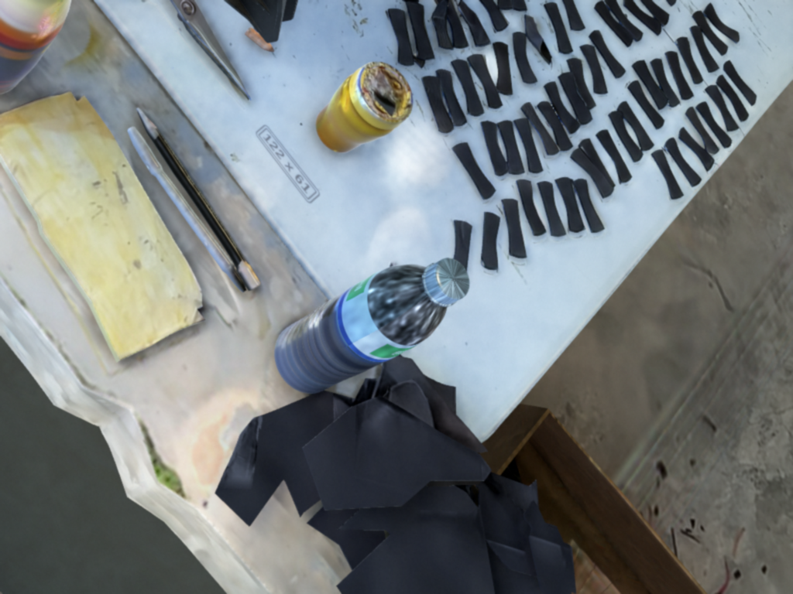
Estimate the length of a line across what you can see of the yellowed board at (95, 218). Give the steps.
Actual size ≈ 20.5 cm
Edge pixels: (27, 102), (165, 337)
Size in pixels = √((165 - 27)² + (337 - 102)²) = 273 px
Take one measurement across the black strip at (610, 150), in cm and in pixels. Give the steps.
Actual size ≈ 6.1 cm
Edge pixels: (600, 130), (627, 181)
Size in pixels = √((627 - 600)² + (181 - 130)²) = 58 px
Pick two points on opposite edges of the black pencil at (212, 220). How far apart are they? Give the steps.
Actual size ≈ 16.9 cm
Edge pixels: (140, 109), (255, 287)
Size in pixels = √((255 - 140)² + (287 - 109)²) = 212 px
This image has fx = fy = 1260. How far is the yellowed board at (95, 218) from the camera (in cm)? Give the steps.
Depth = focal length × actual size / size in pixels = 1260 × 20.5 / 273 = 94.6 cm
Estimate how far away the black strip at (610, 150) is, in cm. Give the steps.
Depth = focal length × actual size / size in pixels = 1260 × 6.1 / 58 = 132.5 cm
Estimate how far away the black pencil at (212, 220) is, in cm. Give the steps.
Depth = focal length × actual size / size in pixels = 1260 × 16.9 / 212 = 100.4 cm
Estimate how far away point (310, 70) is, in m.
1.140
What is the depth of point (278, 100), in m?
1.108
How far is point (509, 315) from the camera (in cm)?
119.1
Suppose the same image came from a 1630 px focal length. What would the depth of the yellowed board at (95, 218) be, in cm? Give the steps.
Depth = focal length × actual size / size in pixels = 1630 × 20.5 / 273 = 122.4 cm
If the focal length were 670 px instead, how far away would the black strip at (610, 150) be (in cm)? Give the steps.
Depth = focal length × actual size / size in pixels = 670 × 6.1 / 58 = 70.5 cm
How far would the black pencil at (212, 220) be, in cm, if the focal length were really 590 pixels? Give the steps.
Depth = focal length × actual size / size in pixels = 590 × 16.9 / 212 = 47.0 cm
